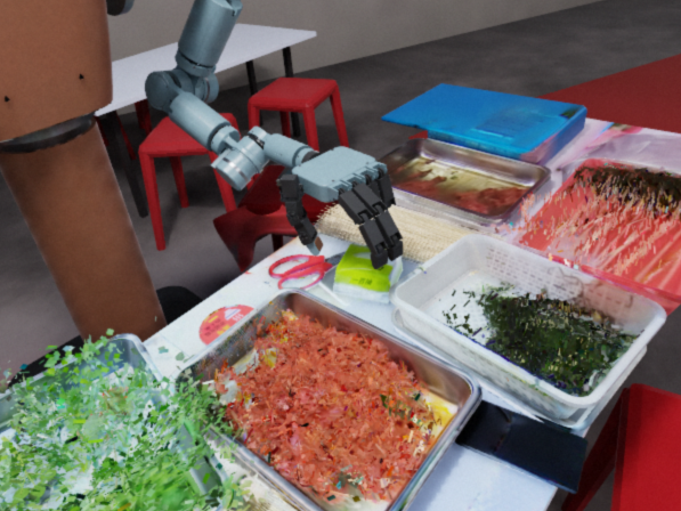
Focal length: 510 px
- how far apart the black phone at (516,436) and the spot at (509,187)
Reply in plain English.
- They're about 63.2 cm apart.
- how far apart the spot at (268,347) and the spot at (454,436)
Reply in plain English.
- They're about 30.7 cm apart.
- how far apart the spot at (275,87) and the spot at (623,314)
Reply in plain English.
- They're about 178.5 cm apart.
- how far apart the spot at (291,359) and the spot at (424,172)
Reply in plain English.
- They're about 64.4 cm apart.
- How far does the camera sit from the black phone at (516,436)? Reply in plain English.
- Maybe 65.2 cm.
